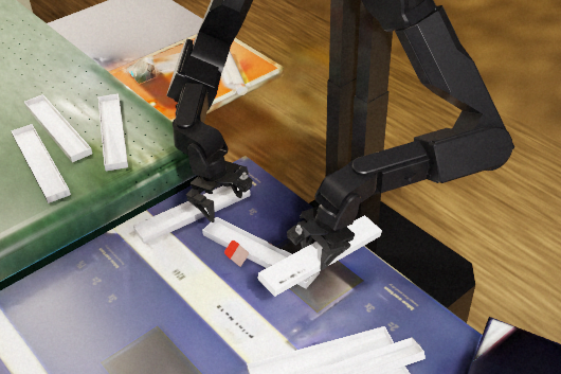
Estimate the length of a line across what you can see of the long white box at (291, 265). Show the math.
Actual span ≈ 5.8 cm
Edges: (287, 257), (300, 281)
Span in the image = √((300 − 287)² + (281 − 257)²) = 27 px
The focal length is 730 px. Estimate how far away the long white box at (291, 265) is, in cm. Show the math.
Distance = focal length × actual span ÷ span in the image = 730 × 5.8 ÷ 27 = 156.8 cm
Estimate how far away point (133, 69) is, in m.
2.16
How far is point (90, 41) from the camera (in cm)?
231.4
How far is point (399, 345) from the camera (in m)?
1.48
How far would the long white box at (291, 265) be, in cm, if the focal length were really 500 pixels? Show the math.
Distance = focal length × actual span ÷ span in the image = 500 × 5.8 ÷ 27 = 107.4 cm
